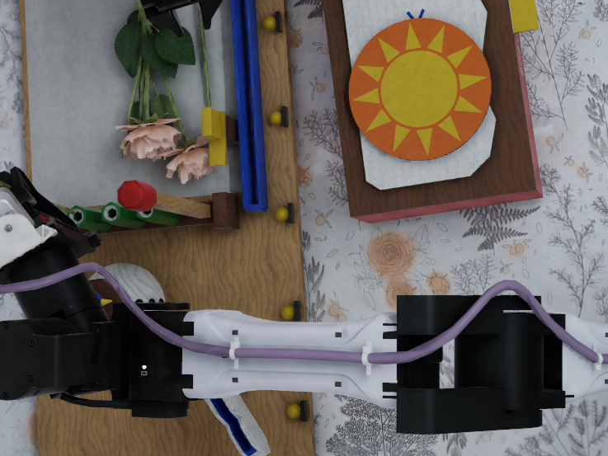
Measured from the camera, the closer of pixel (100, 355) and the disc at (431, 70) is pixel (100, 355).
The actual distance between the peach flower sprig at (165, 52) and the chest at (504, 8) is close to 13.4 inches.
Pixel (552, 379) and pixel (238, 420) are 14.3 inches apart.
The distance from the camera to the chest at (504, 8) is 45.5 inches.
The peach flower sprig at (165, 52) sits 50.2 inches from the camera.
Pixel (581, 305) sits 47.5 inches from the camera.
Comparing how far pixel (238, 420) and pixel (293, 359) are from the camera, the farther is pixel (238, 420).
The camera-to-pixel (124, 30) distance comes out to 51.3 inches.
